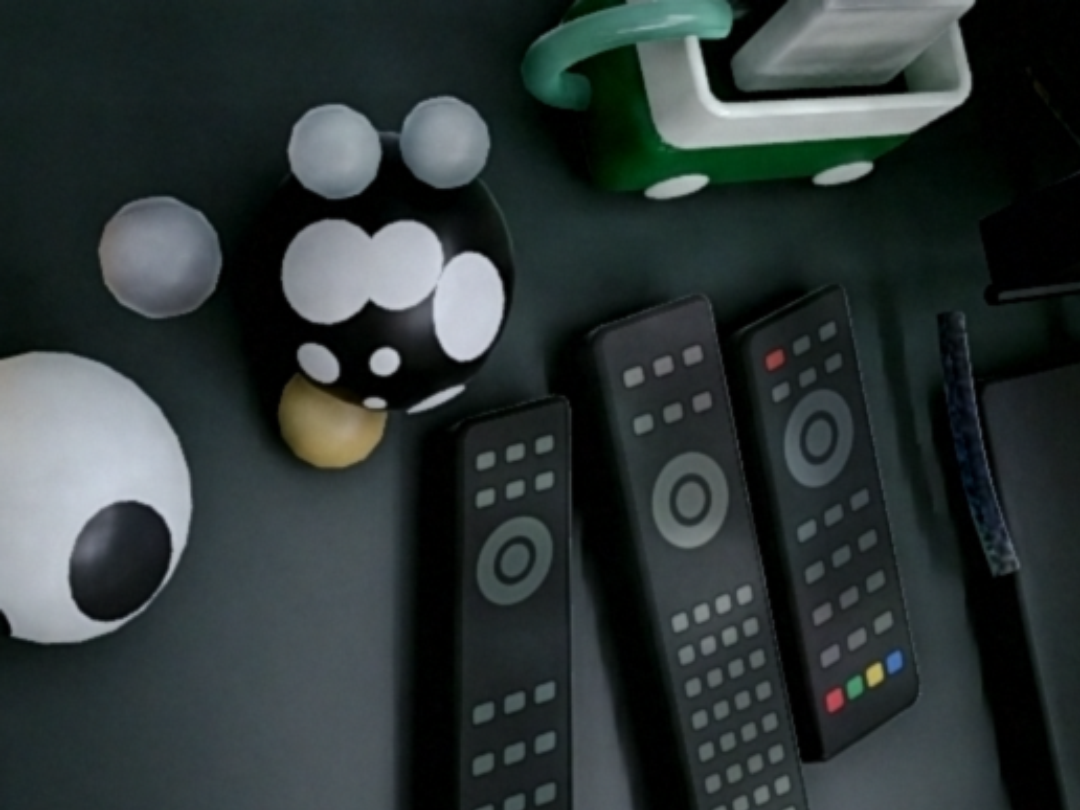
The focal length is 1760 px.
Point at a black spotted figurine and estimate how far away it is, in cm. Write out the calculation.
Position in the image: (365, 273)
Edges: (257, 299), (512, 254)
Apparent size = sqrt((512 - 257)^2 + (299 - 254)^2) = 259 px
Real size ≈ 7.5 cm
Distance from the camera = focal length * real size / apparent size = 1760 * 7.5 / 259 = 51.0 cm
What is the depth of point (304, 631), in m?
0.531
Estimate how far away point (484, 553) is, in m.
0.539
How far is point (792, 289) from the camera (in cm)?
63.5
